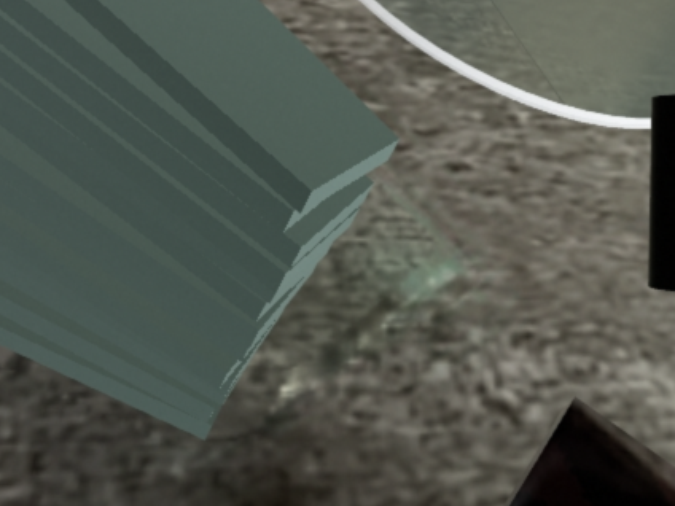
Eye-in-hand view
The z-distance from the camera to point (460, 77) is 32 centimetres.
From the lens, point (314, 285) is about 25 centimetres away.
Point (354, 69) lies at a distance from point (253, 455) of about 13 centimetres.
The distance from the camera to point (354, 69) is 31 centimetres.
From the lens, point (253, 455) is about 22 centimetres away.
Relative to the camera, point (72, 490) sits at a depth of 20 centimetres.
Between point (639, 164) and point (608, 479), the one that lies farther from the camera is point (639, 164).
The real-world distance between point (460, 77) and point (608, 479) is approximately 19 centimetres.
